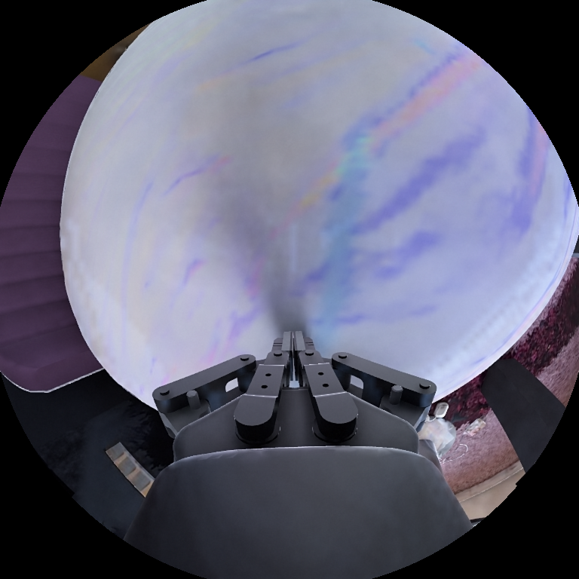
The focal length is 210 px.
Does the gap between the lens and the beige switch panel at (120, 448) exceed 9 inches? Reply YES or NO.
YES
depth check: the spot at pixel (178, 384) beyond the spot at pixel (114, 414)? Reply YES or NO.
NO
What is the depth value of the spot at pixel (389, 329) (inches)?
roughly 5.1 inches
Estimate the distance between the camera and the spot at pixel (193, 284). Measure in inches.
roughly 7.5 inches
